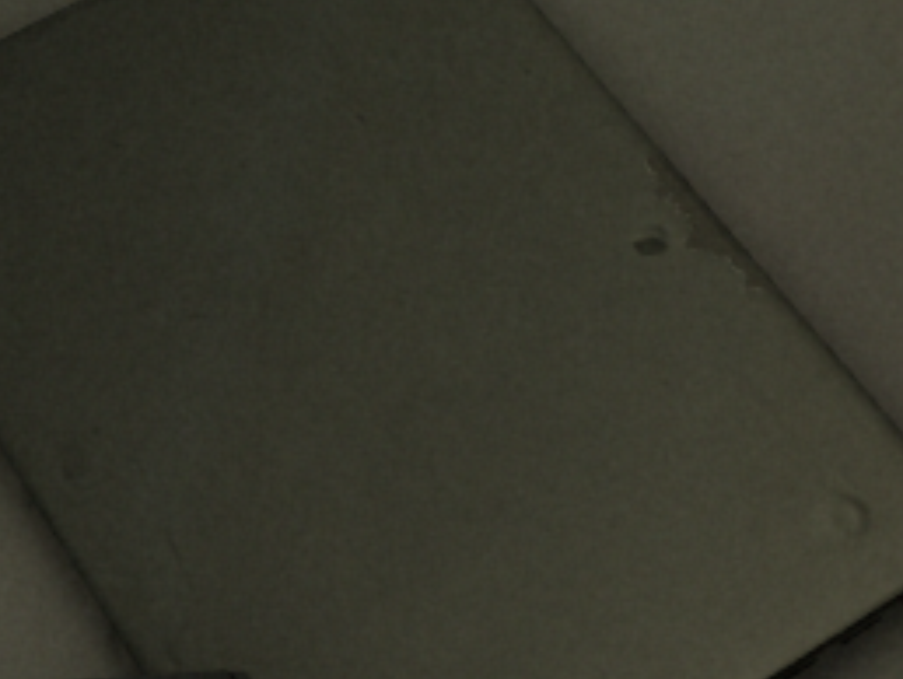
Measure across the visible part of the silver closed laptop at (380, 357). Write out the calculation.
Physical span ≈ 24.7 cm
Edges: (69, 556), (678, 168)
Span in pixels = √((678 − 69)² + (556 − 168)²) = 722 px
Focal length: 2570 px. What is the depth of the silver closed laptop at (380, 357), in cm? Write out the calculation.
Depth = focal length × physical span / span in pixels = 2570 × 24.7 / 722 = 87.9 cm
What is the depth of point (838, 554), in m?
0.816
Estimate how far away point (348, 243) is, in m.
0.884
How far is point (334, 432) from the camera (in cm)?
84.5
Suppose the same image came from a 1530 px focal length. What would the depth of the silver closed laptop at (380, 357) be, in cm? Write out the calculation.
Depth = focal length × physical span / span in pixels = 1530 × 24.7 / 722 = 52.3 cm
